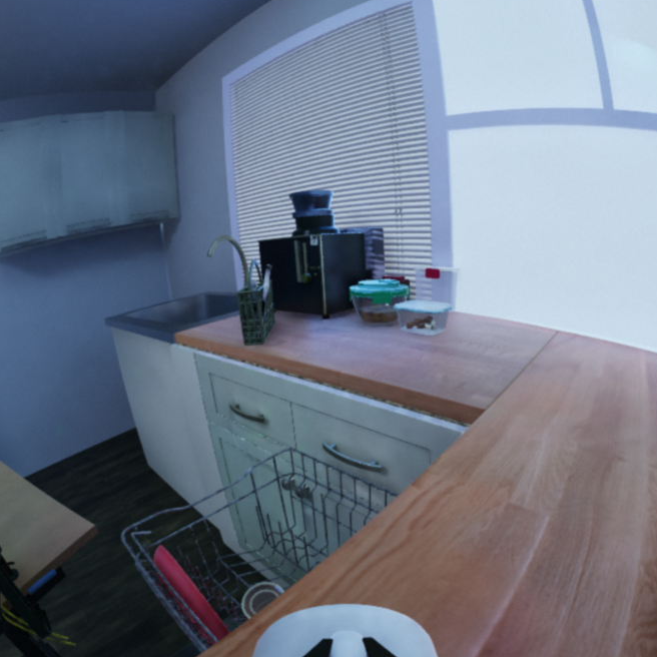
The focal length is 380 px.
Which is the more faraway one, the spot at pixel (431, 567) or the food container at pixel (422, 320)? -> Farther: the food container at pixel (422, 320)
Estimate the camera's range to the cutlery basket at pixel (241, 299). Roughly is fine. -> Somewhere near 38 in.
please estimate depth for the spot at pixel (216, 471)
Roughly is fine. -> It's 46 in away.
Quick one: depth of the spot at pixel (177, 594)? Roughly is fine. -> 14 in.
Distance of the spot at pixel (430, 629) from the lens? Roughly is fine. -> Approximately 8 in.
Find the difference in distance from the camera, the spot at pixel (321, 466) versus the spot at pixel (642, 596). Roughly is fine. -> 24 in behind.
How far off is the cutlery basket at pixel (241, 299) from the food container at pixel (422, 320)? Roughly is fine. -> The distance is about 18 in.
The spot at pixel (180, 390): more than 20 in from the lens or not? (Y/N) -> Y
